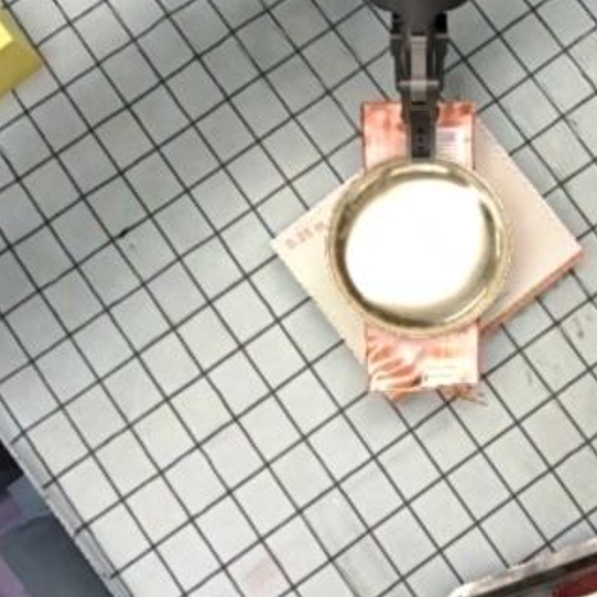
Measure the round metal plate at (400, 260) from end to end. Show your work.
Real size ≈ 13.9 cm
Edge pixels: (325, 245), (512, 245)
Size in pixels = 512 − 325 = 187 px
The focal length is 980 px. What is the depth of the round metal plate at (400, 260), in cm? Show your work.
Depth = focal length × real size ÷ size in pixels = 980 × 13.9 ÷ 187 = 72.8 cm
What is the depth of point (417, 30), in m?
0.637
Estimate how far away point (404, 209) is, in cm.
74.4
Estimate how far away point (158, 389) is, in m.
0.826
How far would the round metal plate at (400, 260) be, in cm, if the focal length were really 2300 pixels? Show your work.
Depth = focal length × real size ÷ size in pixels = 2300 × 13.9 ÷ 187 = 171.0 cm
